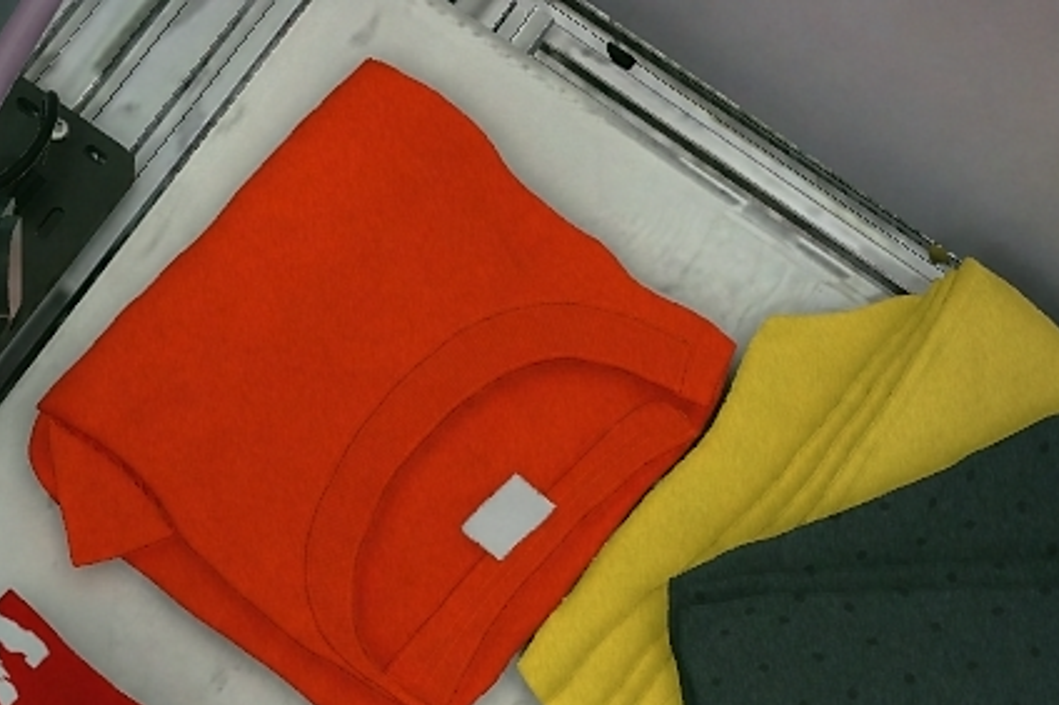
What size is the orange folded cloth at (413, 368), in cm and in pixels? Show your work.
Physical span ≈ 22.5 cm
Opposite edges: (200, 621), (549, 207)
Apparent span = √((549 - 200)² + (621 - 207)²) = 541 px
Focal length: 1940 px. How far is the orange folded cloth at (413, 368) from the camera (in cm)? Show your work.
Distance = focal length · physical span / apparent span = 1940 · 22.5 / 541 = 80.7 cm
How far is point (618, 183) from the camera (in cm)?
82.8
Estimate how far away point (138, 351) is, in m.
0.790
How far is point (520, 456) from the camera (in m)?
0.794
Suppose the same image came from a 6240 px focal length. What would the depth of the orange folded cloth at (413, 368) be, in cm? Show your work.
Distance = focal length · physical span / apparent span = 6240 · 22.5 / 541 = 259.5 cm
